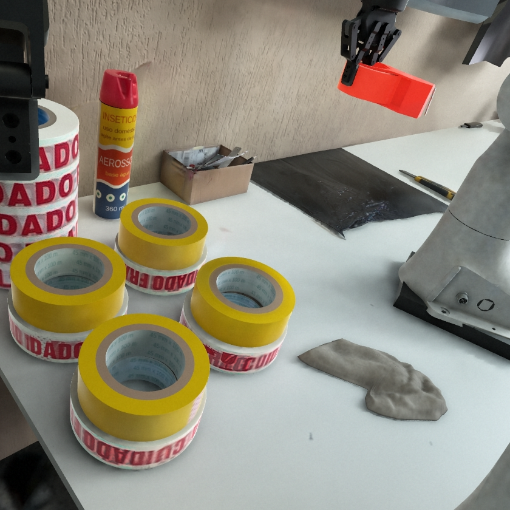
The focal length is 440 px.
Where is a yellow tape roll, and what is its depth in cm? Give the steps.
Position in the image: (159, 407)
Edges: (77, 377), (208, 377)
Apparent size = 208 - 77 = 131 px
Physical size ~ 12.2 cm
Distance = focal length * physical size / apparent size = 440 * 12.2 / 131 = 41.0 cm
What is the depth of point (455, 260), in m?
0.673
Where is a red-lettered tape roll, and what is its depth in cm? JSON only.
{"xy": [55, 186], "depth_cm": 52.2}
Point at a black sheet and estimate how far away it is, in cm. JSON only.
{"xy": [363, 189], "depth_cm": 110.4}
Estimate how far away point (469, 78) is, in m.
1.696
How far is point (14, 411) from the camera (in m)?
1.050
